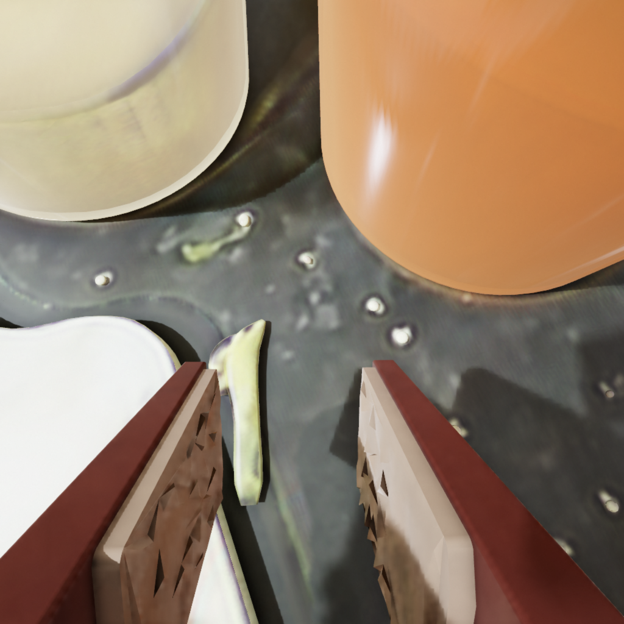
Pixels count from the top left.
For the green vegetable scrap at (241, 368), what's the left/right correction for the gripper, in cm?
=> left by 1.4 cm
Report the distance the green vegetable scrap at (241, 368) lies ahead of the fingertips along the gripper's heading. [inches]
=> approx. 1.7 in
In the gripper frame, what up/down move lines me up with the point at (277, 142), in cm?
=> up by 6.0 cm
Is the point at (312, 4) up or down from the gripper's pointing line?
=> up
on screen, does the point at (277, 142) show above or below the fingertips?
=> above
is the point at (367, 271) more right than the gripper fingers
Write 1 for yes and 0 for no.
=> 1
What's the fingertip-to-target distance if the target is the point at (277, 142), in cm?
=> approx. 10.3 cm
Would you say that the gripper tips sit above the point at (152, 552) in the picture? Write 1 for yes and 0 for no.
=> 1
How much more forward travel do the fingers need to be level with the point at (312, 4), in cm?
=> approx. 11.5 cm
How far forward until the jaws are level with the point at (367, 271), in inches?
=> approx. 2.4 in
